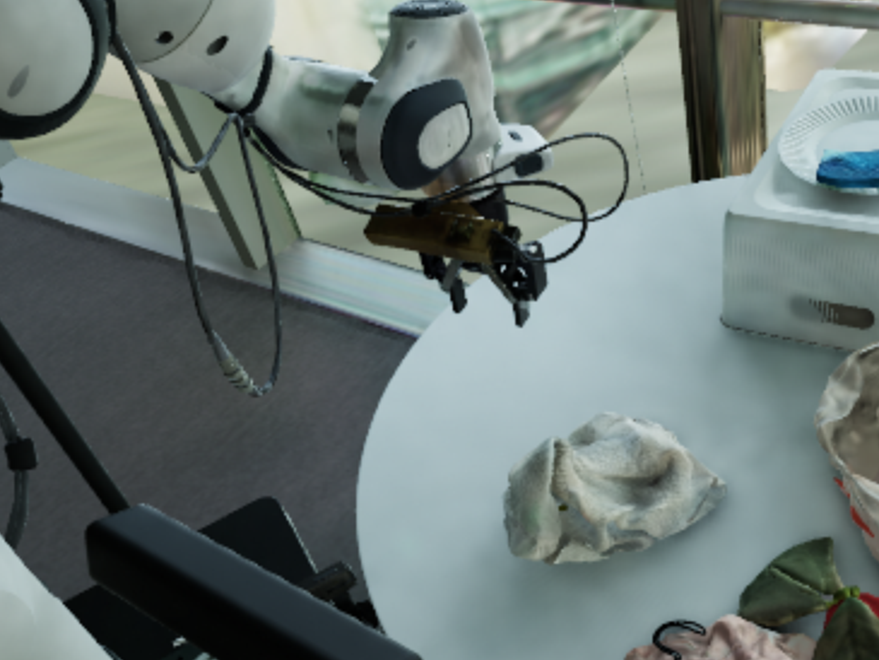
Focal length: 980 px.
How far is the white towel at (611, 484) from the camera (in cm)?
99.0
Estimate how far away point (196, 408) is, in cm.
246.9
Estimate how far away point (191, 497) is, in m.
2.240
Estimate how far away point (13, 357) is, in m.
0.903
